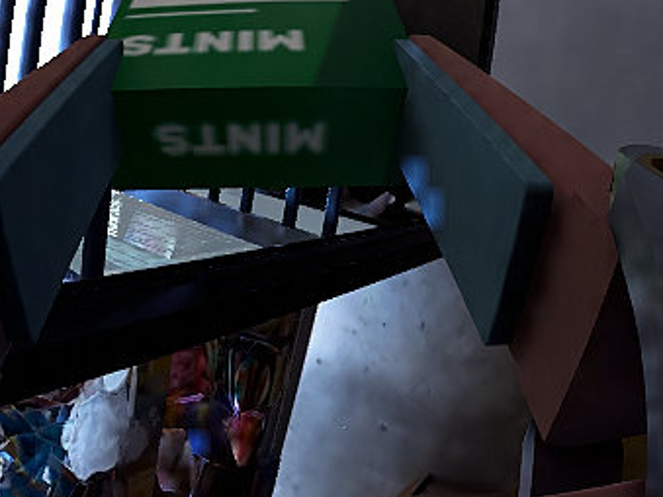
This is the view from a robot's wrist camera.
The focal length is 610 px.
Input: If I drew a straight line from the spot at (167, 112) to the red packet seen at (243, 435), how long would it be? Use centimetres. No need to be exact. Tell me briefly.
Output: Around 84 cm, point to point.
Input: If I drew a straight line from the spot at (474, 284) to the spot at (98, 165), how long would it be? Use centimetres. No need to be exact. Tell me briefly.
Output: Around 6 cm, point to point.
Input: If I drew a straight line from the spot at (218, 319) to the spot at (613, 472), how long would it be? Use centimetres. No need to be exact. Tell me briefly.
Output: Around 31 cm, point to point.
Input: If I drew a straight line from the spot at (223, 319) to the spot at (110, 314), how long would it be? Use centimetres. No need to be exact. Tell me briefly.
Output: Around 9 cm, point to point.
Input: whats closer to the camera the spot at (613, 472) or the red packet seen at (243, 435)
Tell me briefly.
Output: The spot at (613, 472), it seems.
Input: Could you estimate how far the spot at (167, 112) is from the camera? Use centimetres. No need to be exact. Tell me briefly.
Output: I'd estimate 9 cm.
